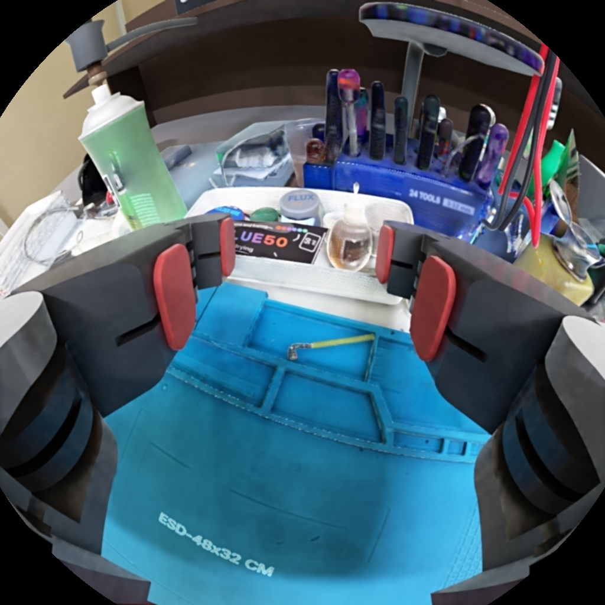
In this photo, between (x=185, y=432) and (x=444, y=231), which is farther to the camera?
(x=444, y=231)

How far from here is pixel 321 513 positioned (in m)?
0.115

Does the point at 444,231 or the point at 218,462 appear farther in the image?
the point at 444,231

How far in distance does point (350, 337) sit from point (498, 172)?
0.257m

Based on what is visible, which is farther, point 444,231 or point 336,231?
point 444,231

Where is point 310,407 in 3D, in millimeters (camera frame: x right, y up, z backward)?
(5, -71, -154)

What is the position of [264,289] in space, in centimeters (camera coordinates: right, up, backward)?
(-3.3, 1.1, -21.0)

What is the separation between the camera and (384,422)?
142mm

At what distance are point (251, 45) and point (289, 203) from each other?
27.53 inches

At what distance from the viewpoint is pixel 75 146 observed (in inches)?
27.63

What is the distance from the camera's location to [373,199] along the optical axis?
21.3 cm

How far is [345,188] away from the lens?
216 mm

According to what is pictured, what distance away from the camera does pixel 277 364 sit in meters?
0.168

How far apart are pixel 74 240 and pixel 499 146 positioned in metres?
0.601

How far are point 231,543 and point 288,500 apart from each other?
56 mm

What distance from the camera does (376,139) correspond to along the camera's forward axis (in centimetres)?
16.9

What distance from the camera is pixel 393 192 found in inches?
8.00

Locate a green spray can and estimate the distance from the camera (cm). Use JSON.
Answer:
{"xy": [140, 166], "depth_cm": 15.6}
